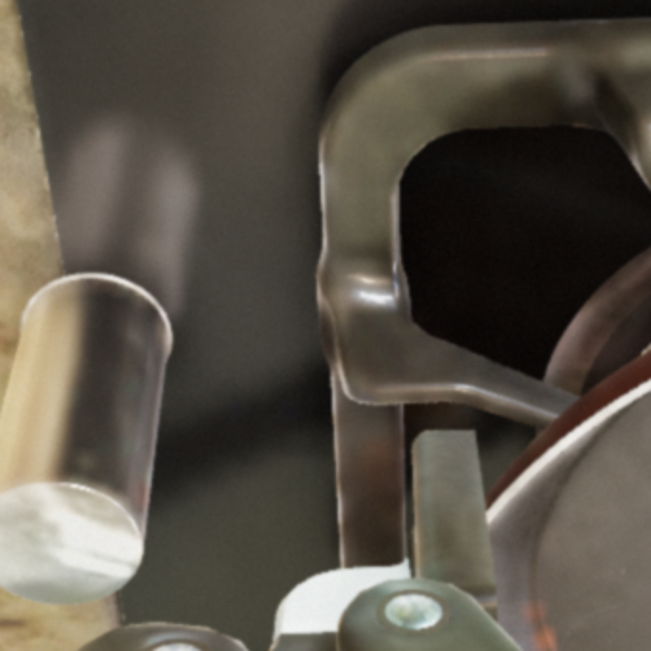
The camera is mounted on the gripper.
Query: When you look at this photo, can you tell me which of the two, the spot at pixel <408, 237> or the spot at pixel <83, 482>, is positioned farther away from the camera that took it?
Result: spot at pixel <408, 237>
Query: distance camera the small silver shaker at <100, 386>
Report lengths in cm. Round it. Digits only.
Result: 33
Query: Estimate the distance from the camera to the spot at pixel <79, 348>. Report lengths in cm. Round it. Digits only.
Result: 34
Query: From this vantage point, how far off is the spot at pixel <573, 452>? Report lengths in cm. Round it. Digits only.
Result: 31
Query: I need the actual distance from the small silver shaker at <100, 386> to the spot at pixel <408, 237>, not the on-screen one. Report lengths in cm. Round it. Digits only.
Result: 8
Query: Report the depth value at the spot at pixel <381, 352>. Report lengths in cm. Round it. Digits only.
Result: 32
